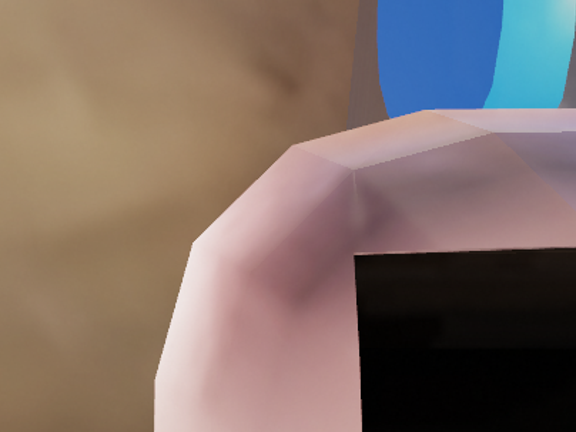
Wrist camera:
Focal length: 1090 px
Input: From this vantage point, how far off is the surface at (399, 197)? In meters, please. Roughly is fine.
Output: 0.11 m
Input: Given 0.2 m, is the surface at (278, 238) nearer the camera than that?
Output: yes
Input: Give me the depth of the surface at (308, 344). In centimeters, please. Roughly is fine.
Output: 10 cm
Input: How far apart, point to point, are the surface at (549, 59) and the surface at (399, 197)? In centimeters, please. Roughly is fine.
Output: 17 cm
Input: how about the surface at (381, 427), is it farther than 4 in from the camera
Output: yes
